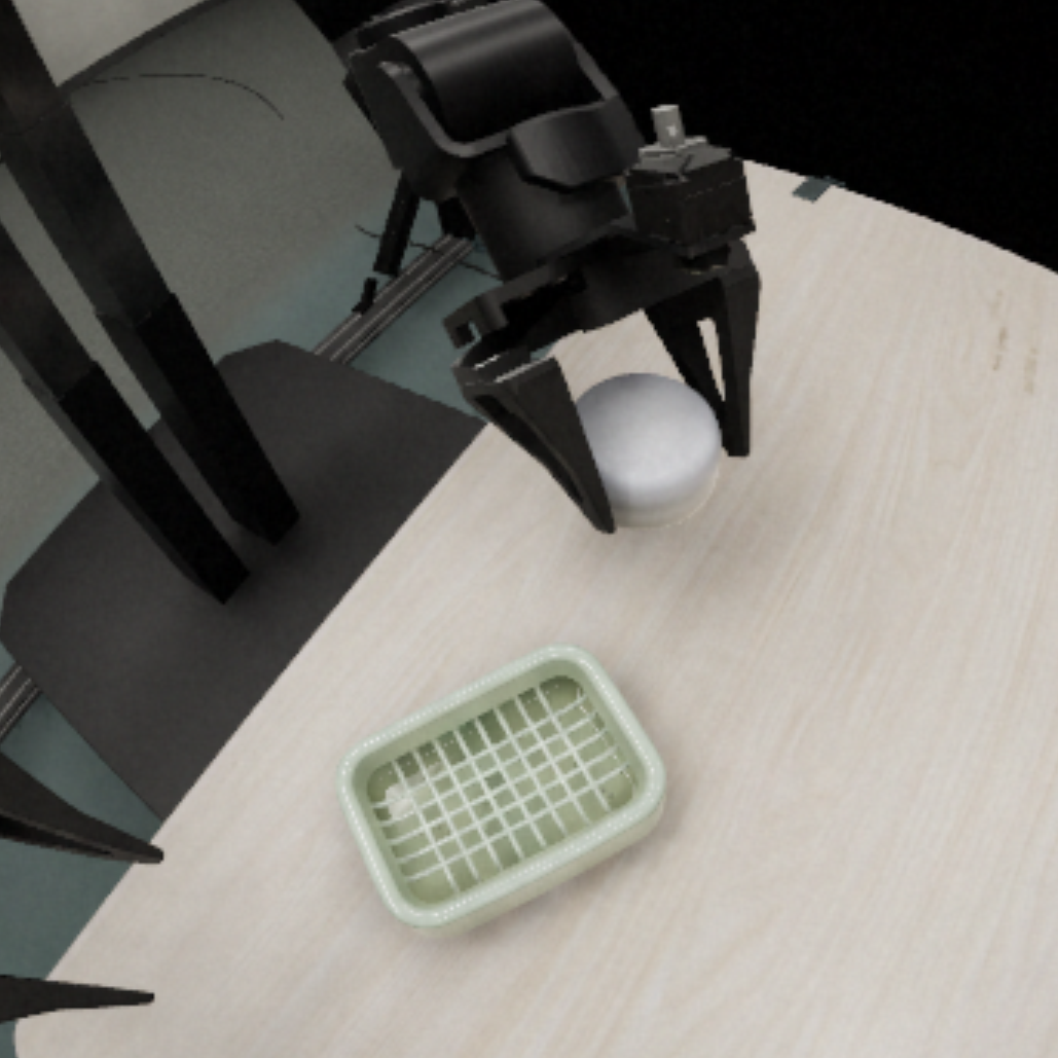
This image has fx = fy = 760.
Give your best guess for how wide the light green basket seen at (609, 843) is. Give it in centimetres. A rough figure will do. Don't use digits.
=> Twelve centimetres
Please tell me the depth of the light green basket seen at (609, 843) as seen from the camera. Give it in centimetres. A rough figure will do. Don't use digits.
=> Twenty-seven centimetres
